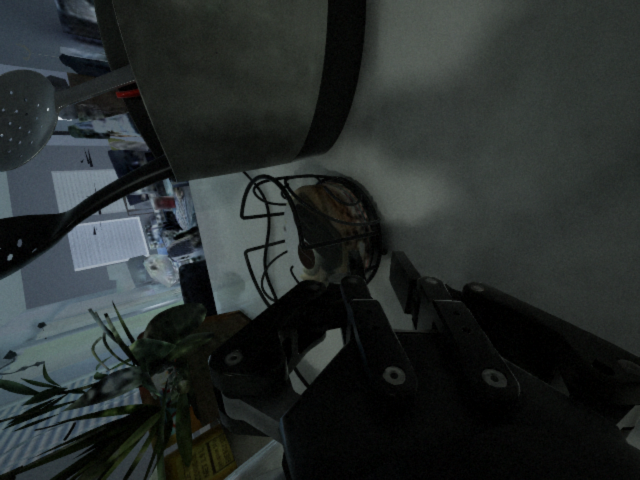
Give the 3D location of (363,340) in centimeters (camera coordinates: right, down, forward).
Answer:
(1.3, 3.1, 8.2)

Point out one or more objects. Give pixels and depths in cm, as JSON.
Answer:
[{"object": "potted plant", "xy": [185, 340], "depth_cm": 43.1}, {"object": "metal utensil", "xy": [40, 89], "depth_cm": 20.8}, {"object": "black slotted utensil", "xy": [48, 234], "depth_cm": 21.4}, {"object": "black wire holder", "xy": [381, 249], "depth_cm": 21.7}]

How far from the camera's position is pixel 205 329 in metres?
0.503

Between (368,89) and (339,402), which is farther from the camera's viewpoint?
(368,89)

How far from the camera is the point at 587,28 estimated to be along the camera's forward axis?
0.114 metres

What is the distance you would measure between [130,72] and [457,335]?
0.262 m

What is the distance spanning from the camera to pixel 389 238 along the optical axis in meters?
0.222

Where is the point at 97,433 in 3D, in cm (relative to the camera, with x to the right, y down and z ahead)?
(-33.7, 29.3, 40.3)

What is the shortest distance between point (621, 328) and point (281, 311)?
0.517 feet

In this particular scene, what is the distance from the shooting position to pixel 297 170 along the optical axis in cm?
30.8

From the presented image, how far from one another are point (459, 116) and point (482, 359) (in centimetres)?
14.4

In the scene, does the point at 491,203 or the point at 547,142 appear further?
the point at 491,203

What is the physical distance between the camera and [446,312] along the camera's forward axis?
0.095 metres

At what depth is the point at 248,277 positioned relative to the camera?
20.12 inches

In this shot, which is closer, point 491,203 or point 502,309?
point 502,309

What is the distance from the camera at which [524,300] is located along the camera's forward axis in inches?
6.02

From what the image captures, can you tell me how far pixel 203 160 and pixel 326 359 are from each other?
0.909 ft

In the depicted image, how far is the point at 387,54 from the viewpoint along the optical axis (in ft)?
0.623
